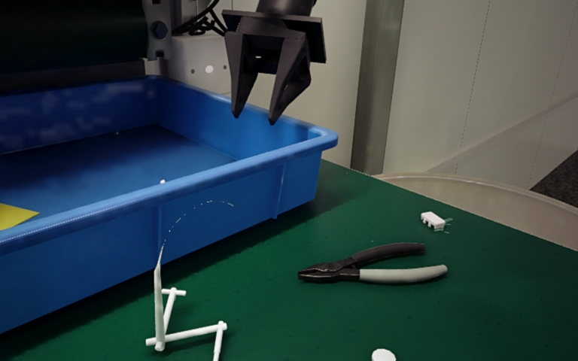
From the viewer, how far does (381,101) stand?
1.172 m

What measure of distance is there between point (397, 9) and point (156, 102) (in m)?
0.676

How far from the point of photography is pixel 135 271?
361mm

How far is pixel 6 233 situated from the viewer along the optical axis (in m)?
0.270

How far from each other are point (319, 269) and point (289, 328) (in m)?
0.065

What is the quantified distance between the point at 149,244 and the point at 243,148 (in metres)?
0.241

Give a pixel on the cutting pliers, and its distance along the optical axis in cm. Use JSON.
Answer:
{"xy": [416, 275], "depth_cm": 37.3}

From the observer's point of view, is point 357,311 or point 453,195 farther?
point 453,195

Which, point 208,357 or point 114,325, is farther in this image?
point 114,325

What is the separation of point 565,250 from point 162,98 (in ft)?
1.825

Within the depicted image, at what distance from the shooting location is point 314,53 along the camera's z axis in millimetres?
485

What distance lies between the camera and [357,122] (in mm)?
1187

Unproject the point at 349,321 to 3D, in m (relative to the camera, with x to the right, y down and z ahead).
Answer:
(0.044, 0.103, 0.333)

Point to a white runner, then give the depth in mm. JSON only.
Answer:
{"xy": [160, 327], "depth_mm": 285}

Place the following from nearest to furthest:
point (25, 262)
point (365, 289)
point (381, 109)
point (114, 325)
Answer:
point (25, 262), point (114, 325), point (365, 289), point (381, 109)

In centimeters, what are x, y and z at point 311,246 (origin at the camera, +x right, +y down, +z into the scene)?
(2.1, 6.1, 42.5)

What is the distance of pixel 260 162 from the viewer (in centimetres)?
39.2

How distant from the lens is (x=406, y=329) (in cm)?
32.8

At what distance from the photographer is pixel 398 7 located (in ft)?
3.615
